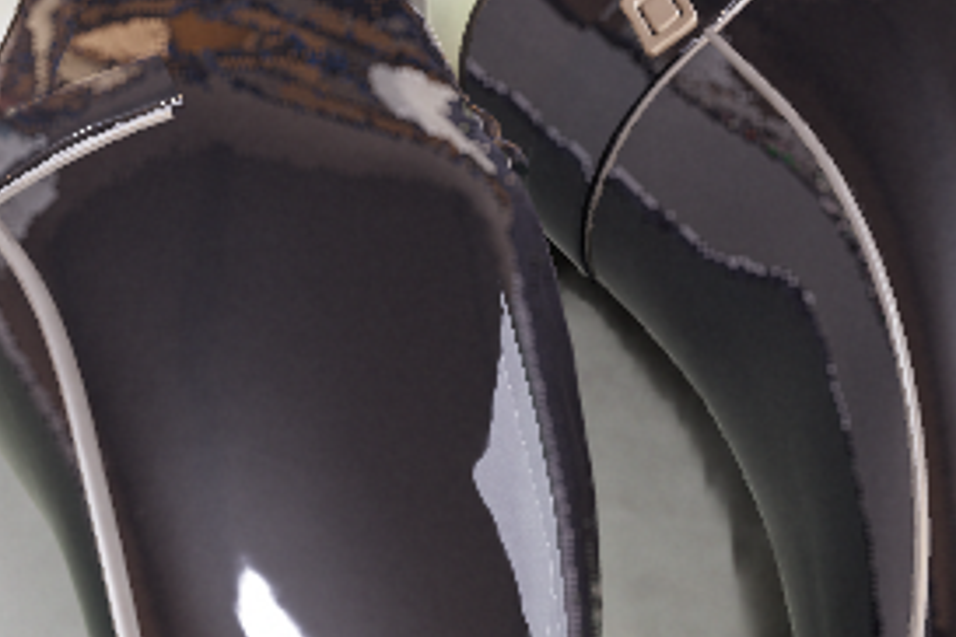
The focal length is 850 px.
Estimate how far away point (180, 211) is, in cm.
7.6
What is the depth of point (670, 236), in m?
0.141
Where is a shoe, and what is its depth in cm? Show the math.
Position in the image: (57, 211)
Endpoints: (66, 564), (577, 376)
Span in the image = sqrt((577 - 66)**2 + (564 - 376)**2) = 544 px
Real span ~ 4.9 cm
Depth = focal length * real span / span in the image = 850 * 4.9 / 544 = 7.7 cm
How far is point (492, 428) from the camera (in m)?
0.070
